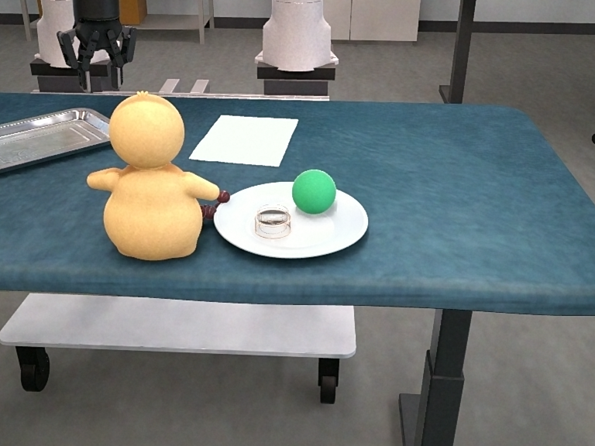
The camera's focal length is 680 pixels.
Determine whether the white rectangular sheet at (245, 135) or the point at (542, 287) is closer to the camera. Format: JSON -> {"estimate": "point at (542, 287)"}
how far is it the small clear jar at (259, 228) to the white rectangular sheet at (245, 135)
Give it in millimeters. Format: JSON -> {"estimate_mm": 356}
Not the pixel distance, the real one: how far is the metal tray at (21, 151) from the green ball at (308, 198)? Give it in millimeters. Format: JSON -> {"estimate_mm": 522}
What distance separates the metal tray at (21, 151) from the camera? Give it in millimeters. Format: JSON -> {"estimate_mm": 1115}
